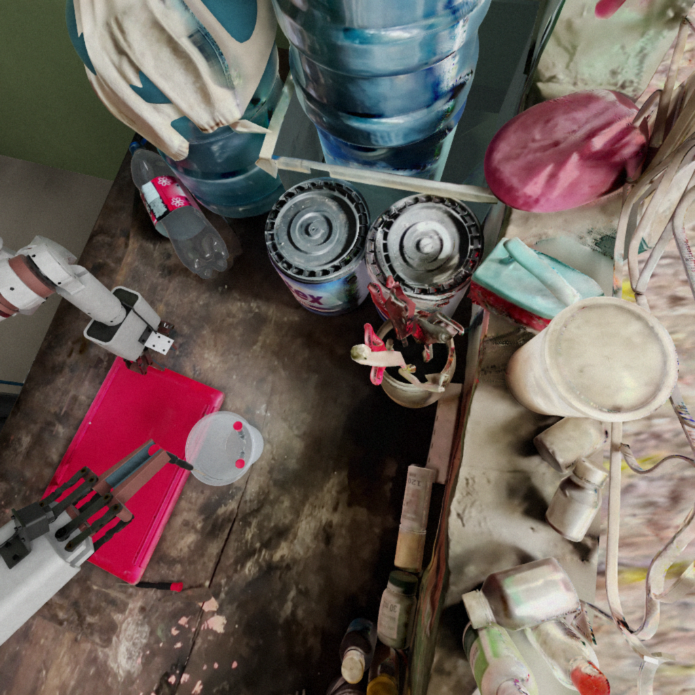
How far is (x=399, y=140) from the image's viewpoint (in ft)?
1.635

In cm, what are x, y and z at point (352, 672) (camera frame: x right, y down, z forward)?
(0.7, 43.5, 48.3)

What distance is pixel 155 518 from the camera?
0.649 metres

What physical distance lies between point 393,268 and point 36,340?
6.135 ft

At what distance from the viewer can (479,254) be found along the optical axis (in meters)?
0.504

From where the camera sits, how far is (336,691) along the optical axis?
52.7 cm

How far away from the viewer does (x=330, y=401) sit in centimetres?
68.8

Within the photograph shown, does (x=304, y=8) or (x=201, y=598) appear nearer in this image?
(x=304, y=8)

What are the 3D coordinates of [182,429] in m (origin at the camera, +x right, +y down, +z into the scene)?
(-0.312, 0.154, 0.682)

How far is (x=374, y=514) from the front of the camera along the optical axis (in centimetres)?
62.9

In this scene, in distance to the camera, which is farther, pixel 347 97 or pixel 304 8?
pixel 347 97

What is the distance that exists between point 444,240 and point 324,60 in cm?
26.1

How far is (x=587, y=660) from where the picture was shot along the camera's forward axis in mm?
319

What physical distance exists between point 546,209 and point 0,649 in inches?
45.04

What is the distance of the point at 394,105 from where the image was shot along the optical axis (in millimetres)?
453

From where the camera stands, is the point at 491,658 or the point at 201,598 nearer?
the point at 491,658

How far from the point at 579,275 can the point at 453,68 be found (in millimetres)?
296
